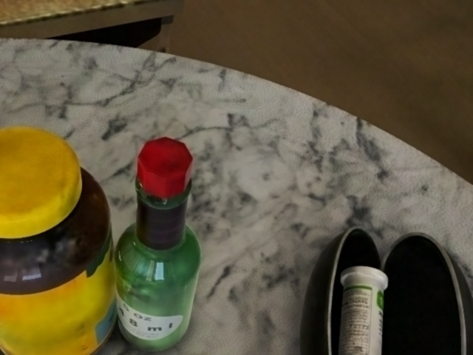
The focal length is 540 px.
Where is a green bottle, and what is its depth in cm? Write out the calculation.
Position in the image: (173, 271)
Endpoints: (114, 260), (200, 267)
Apparent span = sqrt((200 - 114)^2 + (267 - 260)^2) = 86 px
Real span: about 4.7 cm
Depth = focal length * real span / apparent span = 540 * 4.7 / 86 = 29.5 cm
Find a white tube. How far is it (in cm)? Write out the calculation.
Position in the image: (357, 312)
Endpoints: (341, 315), (382, 316)
Apparent span = sqrt((382 - 341)^2 + (316 - 315)^2) = 41 px
Real span: about 2.8 cm
Depth = focal length * real span / apparent span = 540 * 2.8 / 41 = 36.9 cm
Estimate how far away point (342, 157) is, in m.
0.50
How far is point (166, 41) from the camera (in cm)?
83.9
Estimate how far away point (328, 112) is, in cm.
53.1
